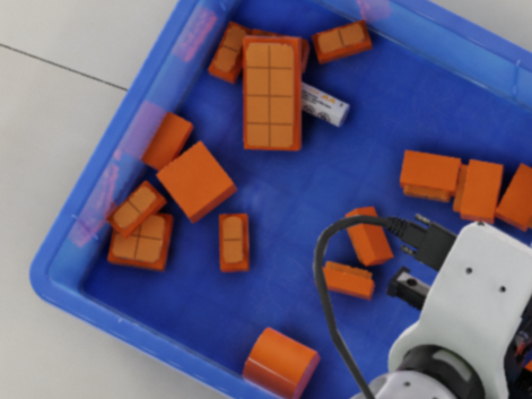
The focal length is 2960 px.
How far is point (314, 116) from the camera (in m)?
1.70
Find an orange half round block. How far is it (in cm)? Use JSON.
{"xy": [289, 375], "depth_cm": 164.4}
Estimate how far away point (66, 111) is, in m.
1.72
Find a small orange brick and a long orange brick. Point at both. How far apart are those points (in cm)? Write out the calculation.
Small orange brick: pixel (237, 262), depth ≈ 167.7 cm
Long orange brick: pixel (264, 123), depth ≈ 168.3 cm
Gap across the image ≈ 8.0 cm
Depth gap = 168.3 − 167.7 = 0.6 cm
Straight-line distance = √(gap across the image² + depth gap²) = √(8.0² + 0.6²) = 8.0 cm
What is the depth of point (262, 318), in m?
1.69
